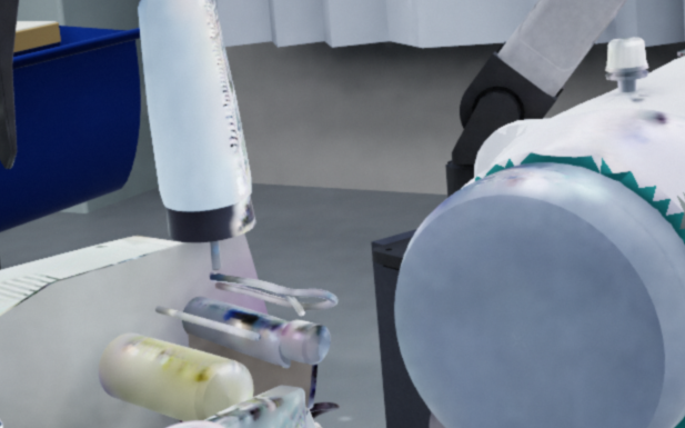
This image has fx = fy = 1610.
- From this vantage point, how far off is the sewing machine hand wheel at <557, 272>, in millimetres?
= 461
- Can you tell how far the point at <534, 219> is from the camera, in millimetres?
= 462
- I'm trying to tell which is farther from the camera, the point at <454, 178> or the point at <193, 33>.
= point at <454, 178>
